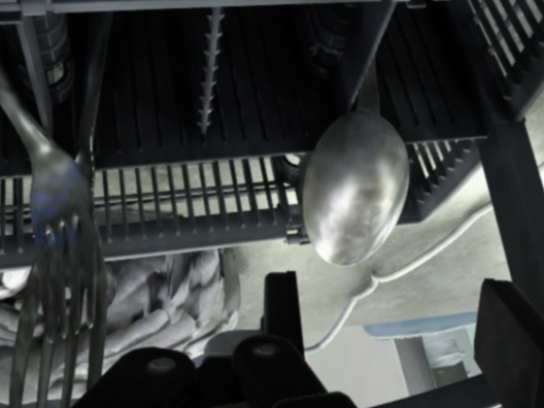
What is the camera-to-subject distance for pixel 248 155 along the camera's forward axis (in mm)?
223

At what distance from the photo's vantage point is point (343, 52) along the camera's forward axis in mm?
223

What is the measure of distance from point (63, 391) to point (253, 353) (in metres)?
0.103

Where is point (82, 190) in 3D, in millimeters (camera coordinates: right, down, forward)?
(-57, -4, 198)

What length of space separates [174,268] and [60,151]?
35.6 centimetres

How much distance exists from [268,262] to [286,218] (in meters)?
0.373

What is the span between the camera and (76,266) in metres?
0.191

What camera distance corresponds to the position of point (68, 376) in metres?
0.199

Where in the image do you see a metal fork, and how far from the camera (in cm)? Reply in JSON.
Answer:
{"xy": [52, 175], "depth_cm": 20.3}

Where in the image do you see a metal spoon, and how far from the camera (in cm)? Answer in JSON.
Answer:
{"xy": [353, 161], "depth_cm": 21.8}

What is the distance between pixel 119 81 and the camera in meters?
0.229

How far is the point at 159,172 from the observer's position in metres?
0.458

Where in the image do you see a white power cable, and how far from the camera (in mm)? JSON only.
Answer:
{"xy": [396, 273], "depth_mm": 672}

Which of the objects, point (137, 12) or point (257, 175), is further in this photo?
point (257, 175)

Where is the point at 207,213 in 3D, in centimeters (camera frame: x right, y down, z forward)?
(-2.8, 0.4, 28.8)

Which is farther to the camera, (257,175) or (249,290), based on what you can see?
(249,290)

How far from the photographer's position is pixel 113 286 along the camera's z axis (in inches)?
18.66

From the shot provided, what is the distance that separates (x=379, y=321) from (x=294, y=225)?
698 mm

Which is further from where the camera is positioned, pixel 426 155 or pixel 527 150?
pixel 426 155

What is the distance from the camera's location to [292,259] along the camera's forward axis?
668 millimetres
